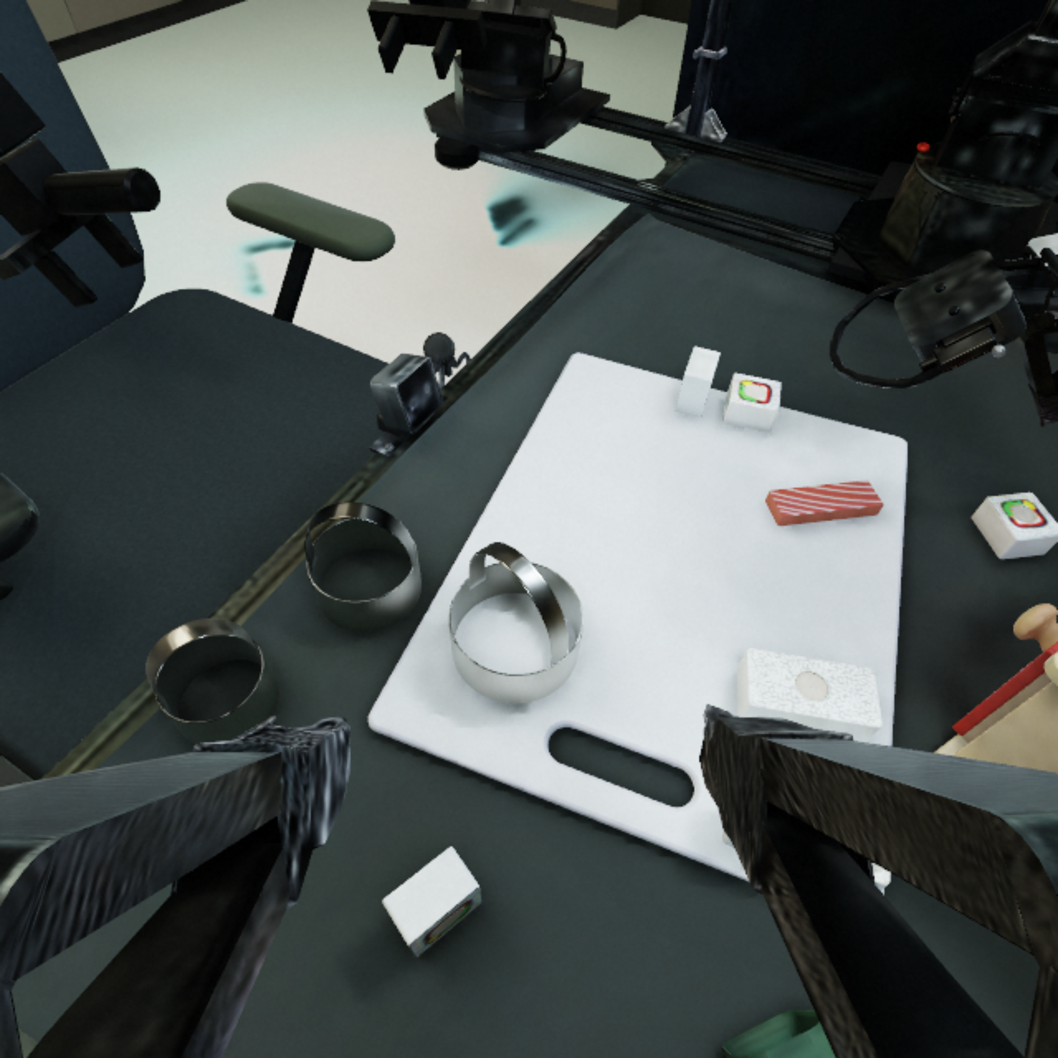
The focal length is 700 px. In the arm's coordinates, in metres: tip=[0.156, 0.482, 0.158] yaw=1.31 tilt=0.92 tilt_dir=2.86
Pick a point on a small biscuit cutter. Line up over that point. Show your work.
Small biscuit cutter: pixel (179, 657)
Going straight down, the gripper lands at: (509, 950)
Error right in the picture ≈ -0.183 m
Error up in the picture ≈ 0.132 m
Picture right, in the arm's axes = (cos(yaw), sin(yaw)) = (cos(1.31), sin(1.31)) = (0.258, 0.966)
Picture up, in the arm's axes = (-sin(yaw), cos(yaw)) = (-0.966, 0.258)
Move = error right × picture right + error up × picture up = -0.183 × (0.258, 0.966) + 0.132 × (-0.966, 0.258) = (-0.175, -0.143) m
Goal = tip + move = (0.156, 0.482) + (-0.175, -0.143) = (-0.019, 0.339) m
Length of the move = √((-0.175)² + (-0.143)²) = 0.226 m
Already lined up (within 0.02 m)? 0.226 ≥ 0.02, so no
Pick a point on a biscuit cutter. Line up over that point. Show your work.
Biscuit cutter: pixel (386, 614)
Going straight down, the gripper lands at: (509, 950)
Error right in the picture ≈ -0.077 m
Error up in the picture ≈ 0.170 m
Picture right, in the arm's axes = (cos(yaw), sin(yaw)) = (cos(1.31), sin(1.31)) = (0.258, 0.966)
Picture up, in the arm's axes = (-sin(yaw), cos(yaw)) = (-0.966, 0.258)
Move = error right × picture right + error up × picture up = -0.077 × (0.258, 0.966) + 0.170 × (-0.966, 0.258) = (-0.184, -0.031) m
Goal = tip + move = (0.156, 0.482) + (-0.184, -0.031) = (-0.028, 0.451) m
Length of the move = √((-0.184)² + (-0.031)²) = 0.187 m
Already lined up (within 0.02 m)? 0.187 ≥ 0.02, so no
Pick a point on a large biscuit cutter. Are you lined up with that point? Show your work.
Large biscuit cutter: pixel (478, 586)
Going straight down, the gripper lands at: (509, 950)
Error right in the picture ≈ -0.022 m
Error up in the picture ≈ 0.184 m
Picture right, in the arm's axes = (cos(yaw), sin(yaw)) = (cos(1.31), sin(1.31)) = (0.258, 0.966)
Picture up, in the arm's axes = (-sin(yaw), cos(yaw)) = (-0.966, 0.258)
Move = error right × picture right + error up × picture up = -0.022 × (0.258, 0.966) + 0.184 × (-0.966, 0.258) = (-0.183, 0.026) m
Goal = tip + move = (0.156, 0.482) + (-0.183, 0.026) = (-0.027, 0.508) m
Length of the move = √((-0.183)² + 0.026²) = 0.185 m
Lined up (within 0.02 m)? 0.185 ≥ 0.02, so no
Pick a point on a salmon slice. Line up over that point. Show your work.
Salmon slice: pixel (832, 506)
Going straight down, the gripper lands at: (509, 950)
Error right in the picture ≈ 0.214 m
Error up in the picture ≈ 0.260 m
Picture right, in the arm's axes = (cos(yaw), sin(yaw)) = (cos(1.31), sin(1.31)) = (0.258, 0.966)
Picture up, in the arm's axes = (-sin(yaw), cos(yaw)) = (-0.966, 0.258)
Move = error right × picture right + error up × picture up = 0.214 × (0.258, 0.966) + 0.260 × (-0.966, 0.258) = (-0.196, 0.274) m
Goal = tip + move = (0.156, 0.482) + (-0.196, 0.274) = (-0.040, 0.756) m
Length of the move = √((-0.196)² + 0.274²) = 0.337 m
Already lined up (within 0.02 m)? 0.337 ≥ 0.02, so no
